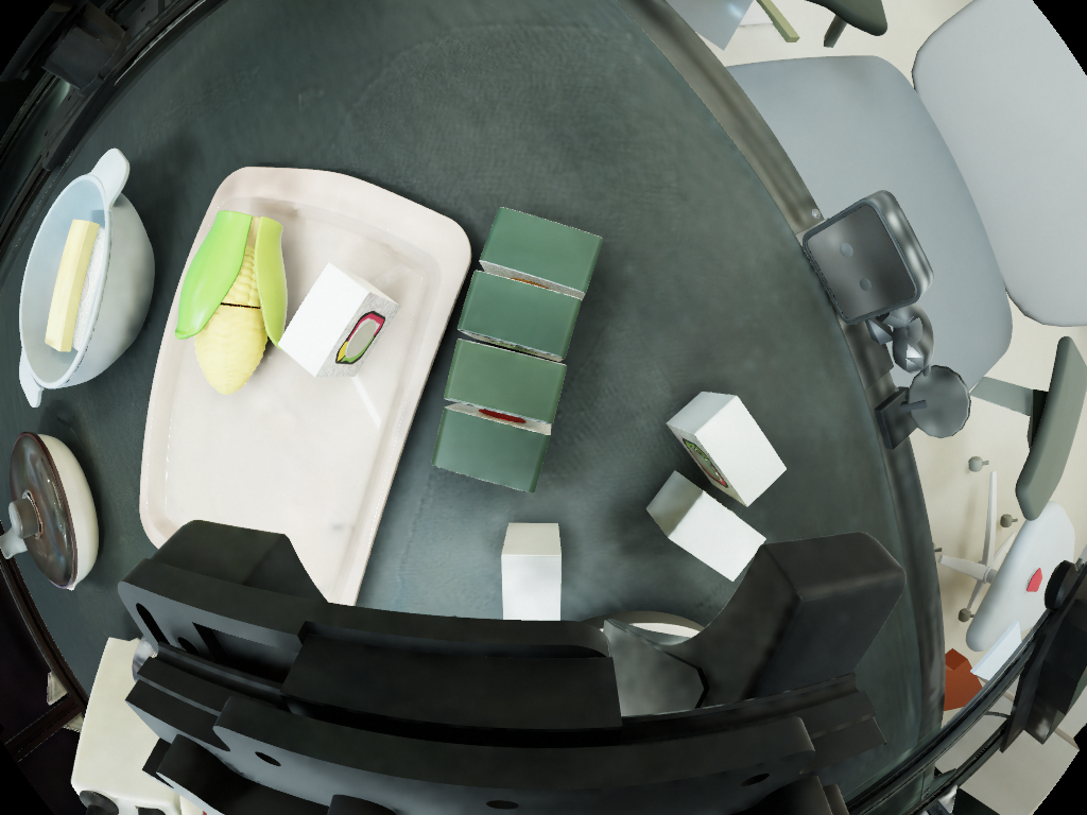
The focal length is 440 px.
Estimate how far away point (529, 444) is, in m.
0.14
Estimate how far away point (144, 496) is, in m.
0.17
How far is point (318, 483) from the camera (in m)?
0.18
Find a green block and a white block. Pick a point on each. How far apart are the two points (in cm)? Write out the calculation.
Green block: at (533, 309), depth ≈ 14.1 cm
White block: at (521, 561), depth ≈ 14.9 cm
Difference across the image ≈ 8.7 cm
Depth difference = 14.9 − 14.1 = 0.8 cm
Distance = √(difference across the image² + depth difference²) = √(8.7² + 0.8²) = 8.7 cm
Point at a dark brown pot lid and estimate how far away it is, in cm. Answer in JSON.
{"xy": [67, 544], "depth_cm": 14.9}
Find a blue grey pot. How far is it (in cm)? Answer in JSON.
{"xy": [121, 301], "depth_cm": 14.1}
